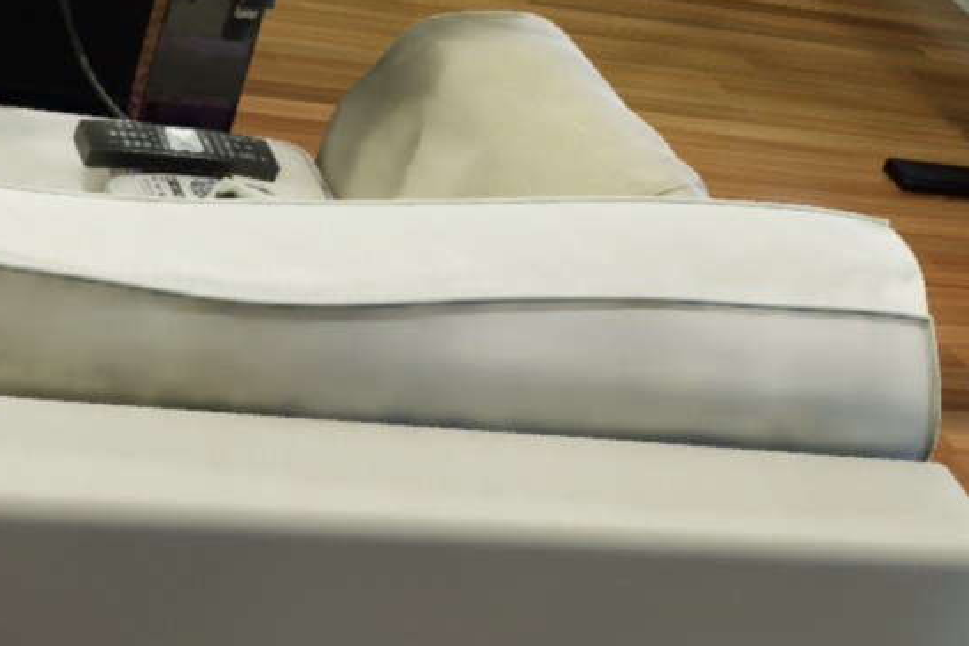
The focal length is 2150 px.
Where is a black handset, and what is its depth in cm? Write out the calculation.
Location: (227, 156)
Opposite edges: (74, 141), (274, 157)
Size in the image = sqrt((274 - 74)**2 + (157 - 141)**2) = 201 px
Actual size ~ 19.1 cm
Distance = focal length * actual size / size in the image = 2150 * 19.1 / 201 = 204.3 cm
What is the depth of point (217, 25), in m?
2.12
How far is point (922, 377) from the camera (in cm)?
127.2
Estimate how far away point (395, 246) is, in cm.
120.2
